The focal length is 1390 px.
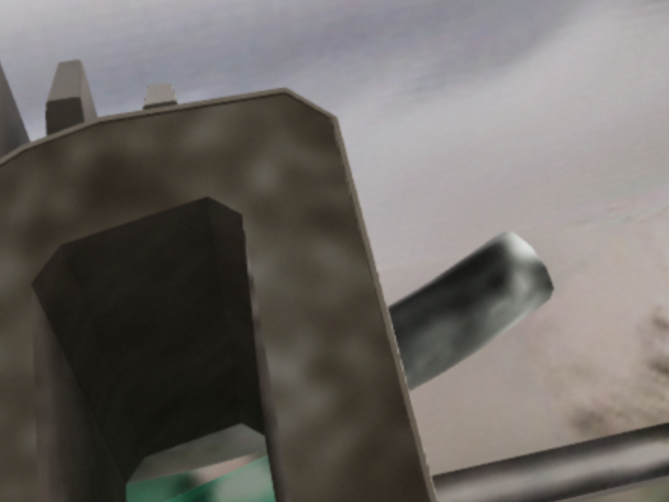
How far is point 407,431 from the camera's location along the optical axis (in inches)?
4.88

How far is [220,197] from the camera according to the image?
0.437ft

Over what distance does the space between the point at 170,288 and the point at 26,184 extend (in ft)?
0.073

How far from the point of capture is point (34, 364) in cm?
12.6

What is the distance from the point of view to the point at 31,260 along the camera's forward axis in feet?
0.427

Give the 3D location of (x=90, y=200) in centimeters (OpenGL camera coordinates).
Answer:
(-2.3, 0.5, -13.3)

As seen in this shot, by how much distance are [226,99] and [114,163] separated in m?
0.013

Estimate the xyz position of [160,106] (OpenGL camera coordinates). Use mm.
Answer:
(-18, 15, -142)

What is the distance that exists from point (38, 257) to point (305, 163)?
0.027 m

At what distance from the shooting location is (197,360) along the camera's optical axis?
170 mm

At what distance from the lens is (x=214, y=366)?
17.4cm

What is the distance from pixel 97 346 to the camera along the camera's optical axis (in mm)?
155

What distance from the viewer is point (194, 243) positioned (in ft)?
0.464
